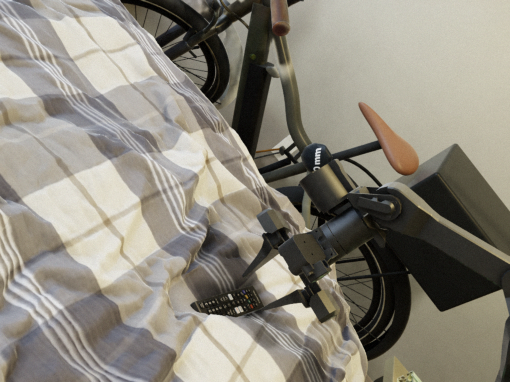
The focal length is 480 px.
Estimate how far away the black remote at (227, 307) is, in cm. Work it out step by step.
True span ≈ 4.1 cm
Edge pixels: (223, 292), (230, 316)
Span in the image = sqrt((230 - 223)^2 + (316 - 292)^2) = 25 px
Distance from the camera = focal length * true span / span in the image = 480 * 4.1 / 25 = 78.7 cm
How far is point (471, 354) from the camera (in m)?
2.133
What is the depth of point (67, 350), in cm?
50.0
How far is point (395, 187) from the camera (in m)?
0.659
